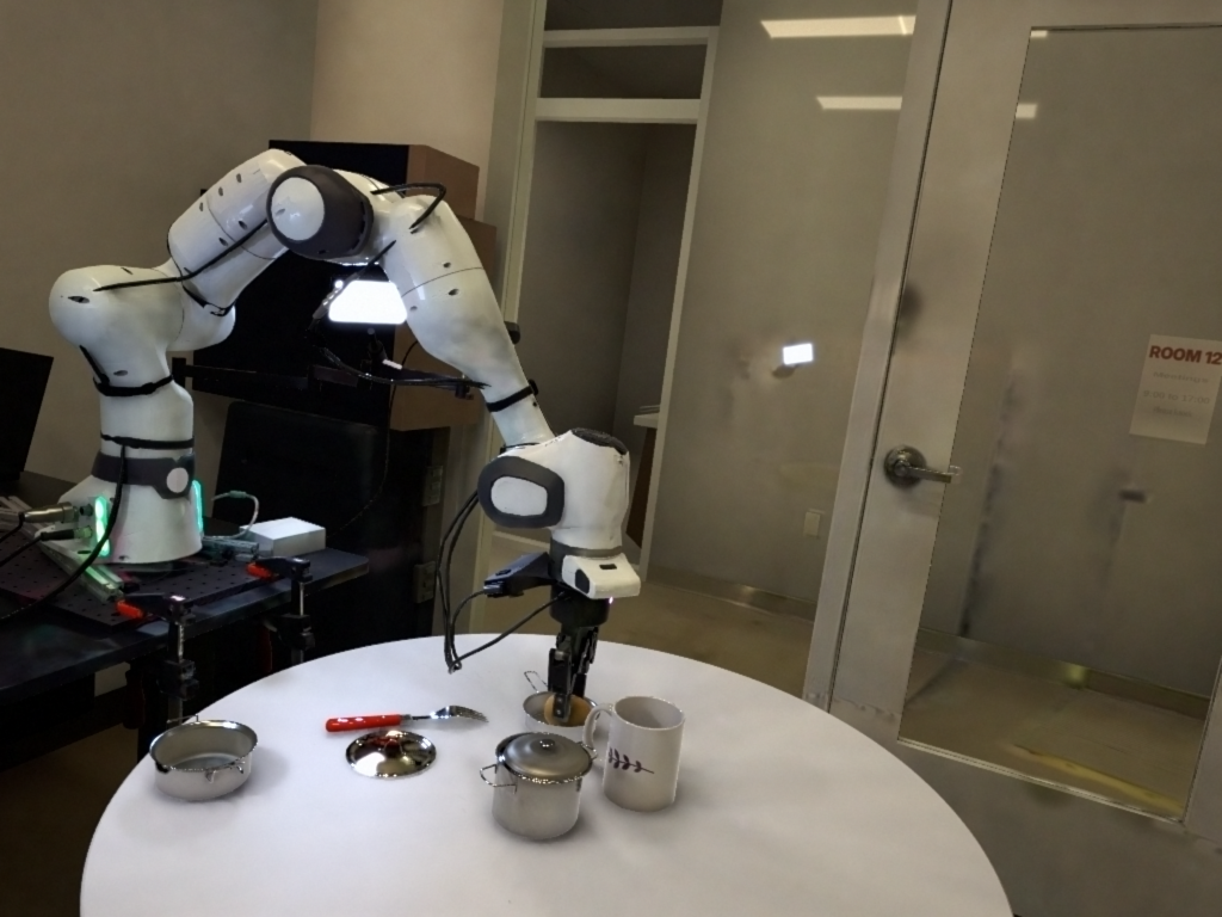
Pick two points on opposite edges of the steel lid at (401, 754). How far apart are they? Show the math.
Physical size: about 10.1 cm
Opposite edges: (345, 754), (436, 754)
Apparent size = 436 - 345 = 91 px
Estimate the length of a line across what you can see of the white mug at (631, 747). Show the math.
Physical size: about 12.2 cm
Opposite edges: (623, 808), (638, 695)
Apparent size = sqrt((638 - 623)^2 + (808 - 695)^2) = 114 px
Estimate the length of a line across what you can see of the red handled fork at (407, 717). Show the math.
Physical size: about 18.9 cm
Opposite edges: (326, 723), (482, 713)
Apparent size = sqrt((482 - 326)^2 + (723 - 713)^2) = 156 px
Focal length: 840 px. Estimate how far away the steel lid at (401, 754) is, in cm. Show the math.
Depth = focal length * physical size / apparent size = 840 * 10.1 / 91 = 93.2 cm
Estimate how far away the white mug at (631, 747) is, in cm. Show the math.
Depth = focal length * physical size / apparent size = 840 * 12.2 / 114 = 89.9 cm
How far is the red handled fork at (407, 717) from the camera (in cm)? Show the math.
Depth = focal length * physical size / apparent size = 840 * 18.9 / 156 = 101.8 cm
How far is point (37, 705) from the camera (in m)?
1.460
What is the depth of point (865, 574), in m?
2.022
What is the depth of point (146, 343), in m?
1.065
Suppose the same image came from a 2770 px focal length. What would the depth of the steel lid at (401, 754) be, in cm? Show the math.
Depth = focal length * physical size / apparent size = 2770 * 10.1 / 91 = 307.4 cm
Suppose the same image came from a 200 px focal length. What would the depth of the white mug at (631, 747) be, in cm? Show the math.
Depth = focal length * physical size / apparent size = 200 * 12.2 / 114 = 21.4 cm
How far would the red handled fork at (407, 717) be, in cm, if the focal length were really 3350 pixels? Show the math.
Depth = focal length * physical size / apparent size = 3350 * 18.9 / 156 = 405.9 cm
